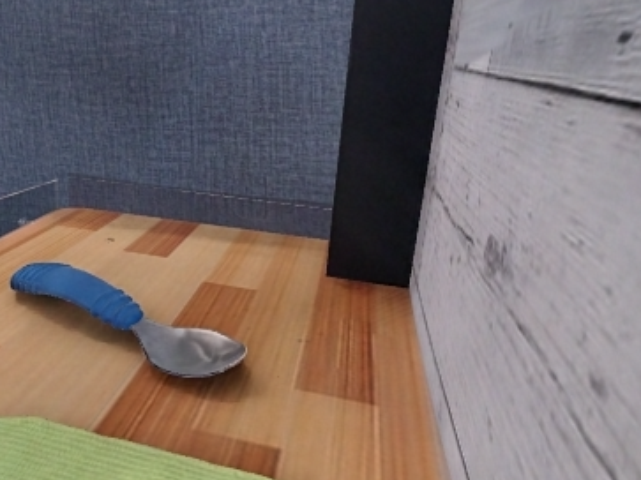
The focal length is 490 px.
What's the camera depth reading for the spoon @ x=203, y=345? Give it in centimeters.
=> The depth is 20.7 centimeters.
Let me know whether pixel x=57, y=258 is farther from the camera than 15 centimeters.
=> yes
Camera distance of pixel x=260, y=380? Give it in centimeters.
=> About 19.7 centimeters from the camera.
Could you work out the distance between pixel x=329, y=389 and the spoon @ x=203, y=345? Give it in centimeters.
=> My estimate is 5.4 centimeters.
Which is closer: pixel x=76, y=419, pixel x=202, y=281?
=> Pixel x=76, y=419 is nearer.
